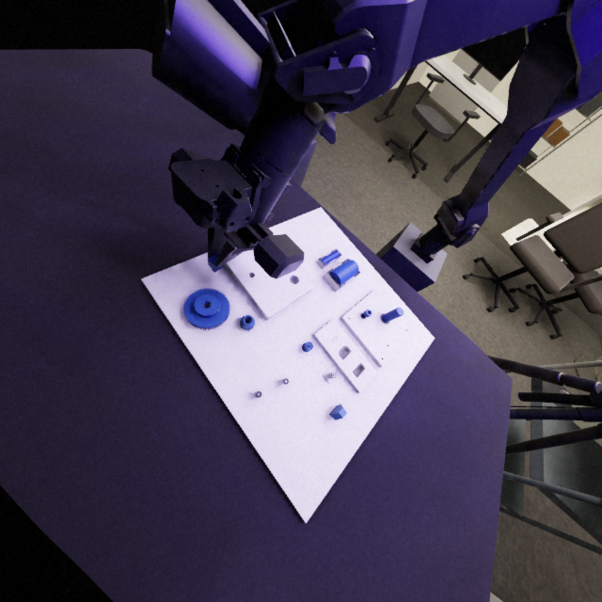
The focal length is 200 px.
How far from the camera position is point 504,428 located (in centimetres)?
40.6

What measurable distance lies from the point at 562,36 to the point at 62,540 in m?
0.66

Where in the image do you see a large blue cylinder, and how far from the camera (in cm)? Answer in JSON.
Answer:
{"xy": [347, 269], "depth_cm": 38.5}

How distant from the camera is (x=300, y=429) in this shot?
283 millimetres

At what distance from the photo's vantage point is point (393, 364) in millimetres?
374

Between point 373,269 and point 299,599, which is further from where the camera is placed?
point 373,269

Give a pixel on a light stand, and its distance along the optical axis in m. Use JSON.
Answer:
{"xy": [514, 415], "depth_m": 0.480}

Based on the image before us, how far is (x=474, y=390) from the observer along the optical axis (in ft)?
1.37

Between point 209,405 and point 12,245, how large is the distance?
32.9 centimetres

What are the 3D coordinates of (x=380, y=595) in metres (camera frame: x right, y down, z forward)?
(0.096, 0.355, 0.246)

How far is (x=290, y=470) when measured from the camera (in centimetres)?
26.1

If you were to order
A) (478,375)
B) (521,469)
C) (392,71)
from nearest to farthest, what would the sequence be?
(392,71) < (478,375) < (521,469)

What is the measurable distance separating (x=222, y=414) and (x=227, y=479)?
70 millimetres

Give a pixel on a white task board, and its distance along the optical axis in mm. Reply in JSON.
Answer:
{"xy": [370, 357], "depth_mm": 363}

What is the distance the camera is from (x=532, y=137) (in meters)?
0.27

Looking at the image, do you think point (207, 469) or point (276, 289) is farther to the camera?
point (276, 289)

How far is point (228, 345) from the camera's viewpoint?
0.971 feet

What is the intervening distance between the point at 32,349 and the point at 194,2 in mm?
353

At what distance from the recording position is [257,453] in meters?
0.26

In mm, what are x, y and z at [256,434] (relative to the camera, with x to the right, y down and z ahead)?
(-58, 172, 265)
